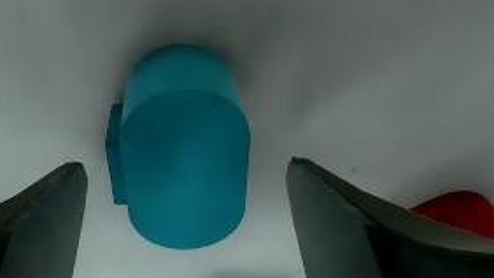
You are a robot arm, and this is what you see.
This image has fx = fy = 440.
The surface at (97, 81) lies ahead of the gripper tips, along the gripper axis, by 2.3 cm.
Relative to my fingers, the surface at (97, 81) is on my left.
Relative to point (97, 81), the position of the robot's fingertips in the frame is lower.
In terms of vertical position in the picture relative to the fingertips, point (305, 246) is further down.
